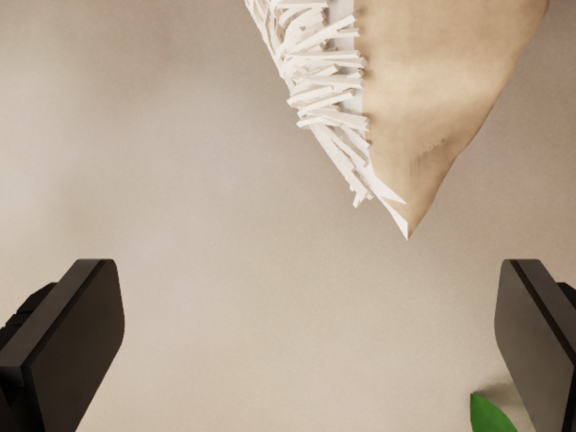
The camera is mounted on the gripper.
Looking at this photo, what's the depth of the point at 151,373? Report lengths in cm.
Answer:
86.5 centimeters from the camera.
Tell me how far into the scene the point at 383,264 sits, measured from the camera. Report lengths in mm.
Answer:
The camera is 716 millimeters from the point at 383,264.
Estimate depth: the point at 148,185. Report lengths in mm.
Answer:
I'd estimate 751 millimeters.
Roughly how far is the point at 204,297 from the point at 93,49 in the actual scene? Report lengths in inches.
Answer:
Somewhere around 14.0 inches.
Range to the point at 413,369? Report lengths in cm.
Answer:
Roughly 76.3 centimeters.
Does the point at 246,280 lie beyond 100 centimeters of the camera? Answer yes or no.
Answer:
No.
